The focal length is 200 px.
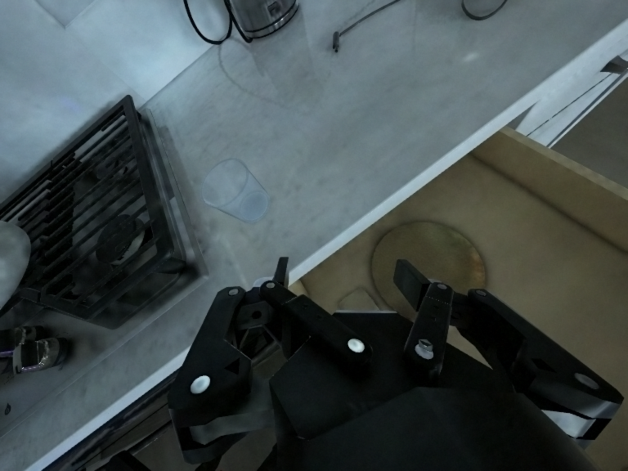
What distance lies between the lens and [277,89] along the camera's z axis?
14.53 inches

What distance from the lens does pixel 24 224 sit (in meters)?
0.406

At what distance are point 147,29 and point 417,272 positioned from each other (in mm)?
719

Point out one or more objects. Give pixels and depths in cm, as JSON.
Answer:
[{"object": "cast iron grate", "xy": [144, 167], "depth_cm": 33.6}, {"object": "clear plastic cup", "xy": [224, 181], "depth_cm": 27.3}]

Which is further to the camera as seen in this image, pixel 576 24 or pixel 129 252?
pixel 129 252

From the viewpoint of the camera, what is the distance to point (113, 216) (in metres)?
0.317

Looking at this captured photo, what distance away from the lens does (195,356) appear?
0.226 feet

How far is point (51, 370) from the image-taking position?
30.0 cm

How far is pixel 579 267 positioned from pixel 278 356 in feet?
3.938

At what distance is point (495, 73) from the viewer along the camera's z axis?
0.807 ft

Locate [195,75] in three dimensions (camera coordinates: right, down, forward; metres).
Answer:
(-0.290, -0.392, 0.486)

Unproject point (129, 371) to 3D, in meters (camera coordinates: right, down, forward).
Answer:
(-0.250, 0.185, 0.268)

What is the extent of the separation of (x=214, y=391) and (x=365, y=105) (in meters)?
0.351

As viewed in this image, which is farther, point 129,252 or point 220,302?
point 129,252

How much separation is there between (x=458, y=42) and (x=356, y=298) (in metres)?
0.420

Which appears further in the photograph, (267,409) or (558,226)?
(558,226)

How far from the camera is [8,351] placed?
29.2cm

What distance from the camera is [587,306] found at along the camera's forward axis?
285 mm
